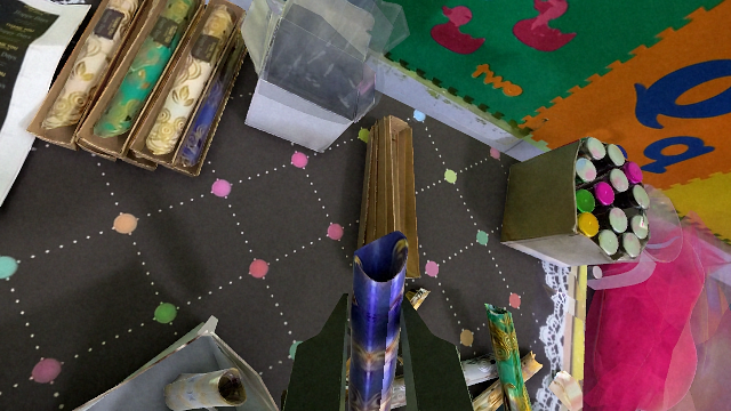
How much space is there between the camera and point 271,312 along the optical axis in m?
0.292

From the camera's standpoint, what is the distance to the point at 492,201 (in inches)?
15.91

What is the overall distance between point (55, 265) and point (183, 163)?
3.95 inches

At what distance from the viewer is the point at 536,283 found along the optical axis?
0.398 m

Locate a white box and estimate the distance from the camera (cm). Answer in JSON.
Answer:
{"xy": [310, 126], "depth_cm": 29.8}

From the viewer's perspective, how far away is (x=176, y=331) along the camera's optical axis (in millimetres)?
265

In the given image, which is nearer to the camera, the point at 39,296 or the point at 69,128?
the point at 39,296

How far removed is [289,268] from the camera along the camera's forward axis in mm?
305

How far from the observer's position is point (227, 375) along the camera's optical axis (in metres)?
0.207

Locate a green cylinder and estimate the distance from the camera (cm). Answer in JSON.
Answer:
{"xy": [169, 39], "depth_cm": 27.8}

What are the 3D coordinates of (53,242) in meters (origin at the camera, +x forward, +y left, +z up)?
(0.251, 0.201, -0.024)

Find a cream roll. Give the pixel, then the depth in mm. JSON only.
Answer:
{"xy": [111, 30], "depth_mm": 278}

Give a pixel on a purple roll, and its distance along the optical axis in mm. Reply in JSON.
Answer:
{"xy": [378, 322], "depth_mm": 127}

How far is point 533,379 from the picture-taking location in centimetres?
36.7

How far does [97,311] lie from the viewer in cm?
25.1

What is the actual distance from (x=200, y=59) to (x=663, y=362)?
2.575ft

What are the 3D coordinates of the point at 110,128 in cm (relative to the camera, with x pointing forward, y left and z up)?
(24.7, 16.2, 4.9)

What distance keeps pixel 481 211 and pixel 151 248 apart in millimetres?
294

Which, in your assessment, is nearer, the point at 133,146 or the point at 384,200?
the point at 133,146

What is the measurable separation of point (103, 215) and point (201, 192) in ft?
0.210

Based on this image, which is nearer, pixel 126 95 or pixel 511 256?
pixel 126 95
